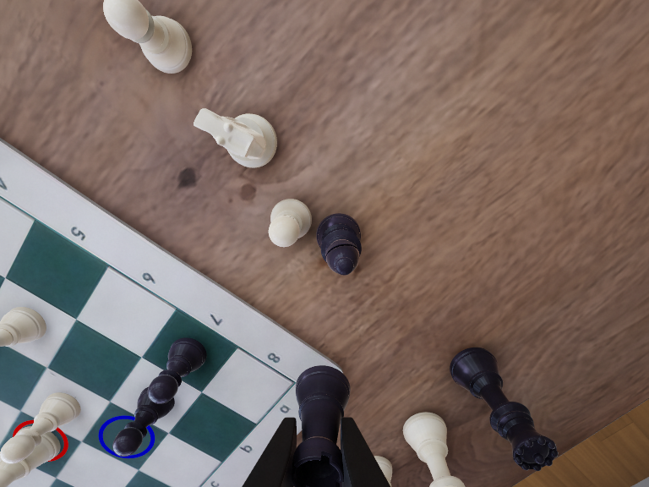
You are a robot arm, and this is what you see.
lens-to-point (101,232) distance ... 13.7 cm
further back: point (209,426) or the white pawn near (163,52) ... point (209,426)
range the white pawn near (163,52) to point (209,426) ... 19.4 cm
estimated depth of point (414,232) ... 14.0 cm
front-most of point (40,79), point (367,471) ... point (367,471)
